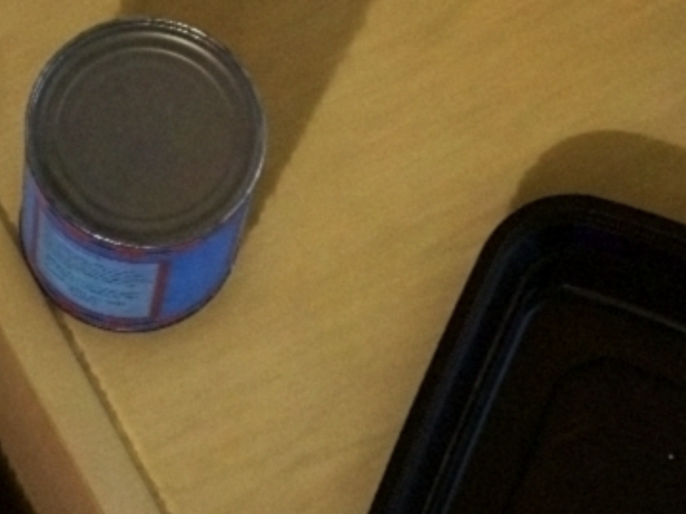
- Estimate the distance between the camera and the blue can located at [169, 138]. In centimeters, please. Answer in a sentence.
- The depth of the blue can located at [169, 138] is 115 cm.
- Estimate the distance between the camera and pixel [665, 211]. In centimeters, please. Tell me briefly.
- The depth of pixel [665, 211] is 127 cm.
- Estimate the distance between the camera and pixel [579, 33]. In centimeters, please. Tell me briefly.
- The depth of pixel [579, 33] is 128 cm.
- Estimate the distance between the camera and pixel [146, 300]. In centimeters, please. Tell me briefly.
- The depth of pixel [146, 300] is 120 cm.
- Estimate the distance between the camera and pixel [560, 119]. In centimeters, please. Tell me briefly.
- The depth of pixel [560, 119] is 127 cm.
- Estimate the distance between the camera and pixel [476, 142]. In centimeters, please. Tell me briefly.
- The depth of pixel [476, 142] is 127 cm.
- Could you estimate how far pixel [130, 237] is from the camera? In centimeters, please. Tell me briefly.
- The camera is separated from pixel [130, 237] by 113 cm.
